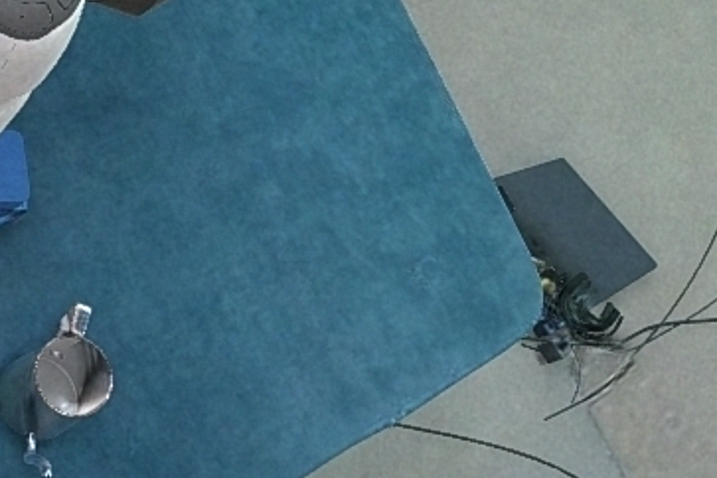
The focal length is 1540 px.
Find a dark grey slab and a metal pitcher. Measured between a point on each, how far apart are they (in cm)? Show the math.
Dark grey slab: at (581, 245), depth: about 252.7 cm
Metal pitcher: at (83, 372), depth: about 123.7 cm
Difference in the image plane: about 68.7 cm
Depth difference = 252.7 - 123.7 = 129.0 cm
Straight-line distance = sqrt(difference in the image plane^2 + depth difference^2) = sqrt(68.7^2 + 129.0^2) = 146.2 cm
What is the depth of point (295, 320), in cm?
138.5
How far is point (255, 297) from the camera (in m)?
1.37
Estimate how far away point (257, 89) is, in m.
1.42
